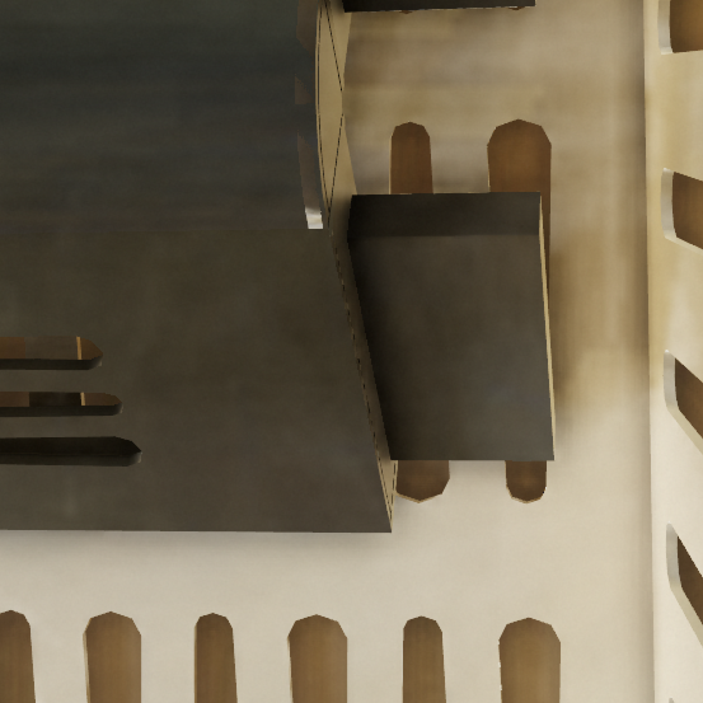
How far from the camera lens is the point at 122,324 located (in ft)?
0.52

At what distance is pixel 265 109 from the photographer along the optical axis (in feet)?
0.46

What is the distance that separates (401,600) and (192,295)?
0.06m

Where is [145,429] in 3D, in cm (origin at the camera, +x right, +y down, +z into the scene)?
(-2.1, 0.8, 17.2)

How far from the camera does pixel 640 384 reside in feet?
0.62

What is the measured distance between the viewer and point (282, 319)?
15.5cm

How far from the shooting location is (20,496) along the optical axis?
184mm

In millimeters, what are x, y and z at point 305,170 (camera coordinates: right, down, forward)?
(-4, -15, 140)

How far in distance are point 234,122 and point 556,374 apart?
64mm

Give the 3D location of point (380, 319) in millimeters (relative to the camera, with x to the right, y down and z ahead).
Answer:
(3, -3, 163)

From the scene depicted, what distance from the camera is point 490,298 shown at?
159 mm

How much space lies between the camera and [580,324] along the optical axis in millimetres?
189

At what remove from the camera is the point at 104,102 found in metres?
0.14

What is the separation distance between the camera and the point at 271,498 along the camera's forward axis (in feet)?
0.59

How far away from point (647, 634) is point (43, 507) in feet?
0.23
